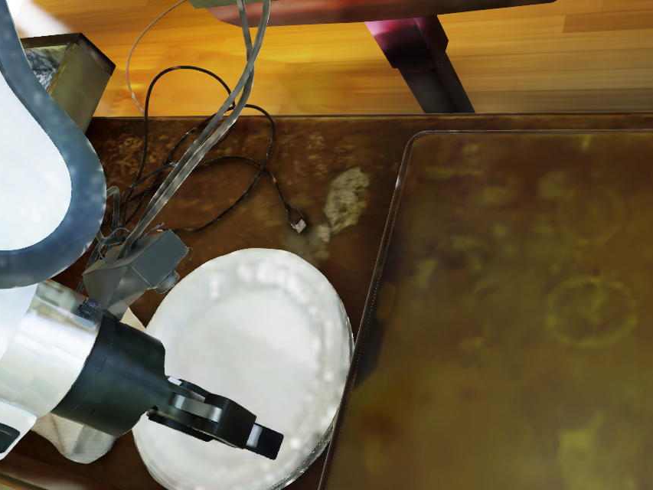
Which is the closer of the two, the point at [58, 396] or the black cable located at [143, 161]?
=> the point at [58, 396]
At what distance from the camera does the point at [608, 217] appear?
=> 504 mm
Which has the larger distance to the camera, the point at [543, 207] or the point at [109, 122]?
=> the point at [109, 122]
Please compute the straight-line distance between the black cable located at [143, 161] and the point at [112, 326].
=> 399 mm
